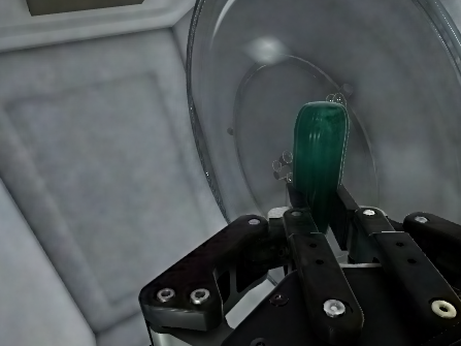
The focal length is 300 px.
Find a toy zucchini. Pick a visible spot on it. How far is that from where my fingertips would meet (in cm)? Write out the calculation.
Where the fingertips would meet: at (312, 197), depth ≈ 16.9 cm
Toy zucchini: at (322, 171), depth ≈ 14.1 cm
Forward = object depth - fingertip depth = 14.1 - 16.9 = -2.8 cm
Right of the fingertips ≈ -0.1 cm
Down from the fingertips ≈ -1.1 cm
Total distance = sqrt(forward^2 + right^2 + down^2) = sqrt((-2.8)^2 + (-0.1)^2 + (-1.1)^2) = 3.0 cm
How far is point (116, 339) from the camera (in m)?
0.339
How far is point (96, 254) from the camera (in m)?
0.338
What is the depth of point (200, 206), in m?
0.388
